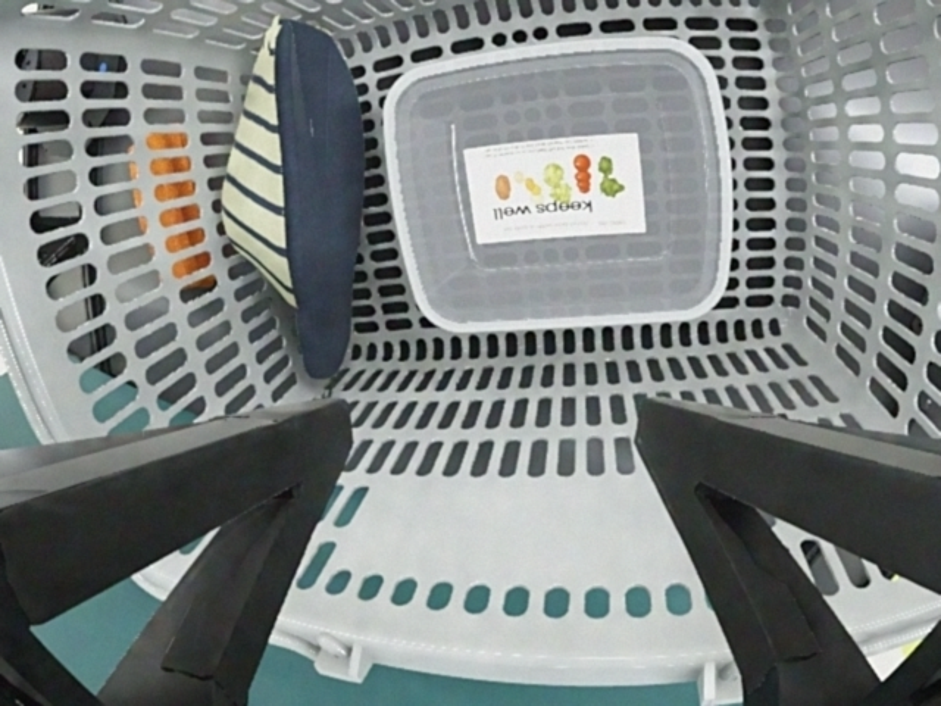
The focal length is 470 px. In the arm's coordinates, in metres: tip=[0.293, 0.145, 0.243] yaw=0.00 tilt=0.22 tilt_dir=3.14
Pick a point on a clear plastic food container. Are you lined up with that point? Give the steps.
Clear plastic food container: at (574, 224)
Going straight down, the gripper lands at: (549, 247)
Error right in the picture: about 0.012 m
Error up in the picture: about 0.014 m
Picture right, in the arm's axes = (cos(yaw), sin(yaw)) = (cos(0.00), sin(0.00)) = (1.000, 0.000)
Picture up, in the arm's axes = (-sin(yaw), cos(yaw)) = (0.000, 1.000)
Move = error right * picture right + error up * picture up = 0.012 * (1.000, 0.000) + 0.014 * (0.000, 1.000) = (0.012, 0.014) m
Target = tip + move = (0.293, 0.145) + (0.012, 0.014) = (0.305, 0.159) m
Distance to move = sqrt(0.012^2 + 0.014^2) = 0.018 m
Lined up (within 0.02 m)? 0.018 < 0.02, so yes
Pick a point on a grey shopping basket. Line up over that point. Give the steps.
Grey shopping basket: at (503, 518)
Going straight down, the gripper lands at: (549, 247)
Error right in the picture: about -0.009 m
Error up in the picture: about -0.110 m
Picture right, in the arm's axes = (cos(yaw), sin(yaw)) = (cos(0.00), sin(0.00)) = (1.000, 0.000)
Picture up, in the arm's axes = (-sin(yaw), cos(yaw)) = (0.000, 1.000)
Move = error right * picture right + error up * picture up = -0.009 * (1.000, 0.000) + (-0.110) * (0.000, 1.000) = (-0.009, -0.110) m
Target = tip + move = (0.293, 0.145) + (-0.009, -0.110) = (0.284, 0.035) m
Distance to move = sqrt((-0.009)^2 + (-0.110)^2) = 0.110 m
Lined up before moving (within 0.02 m)? 0.110 >= 0.02, so no
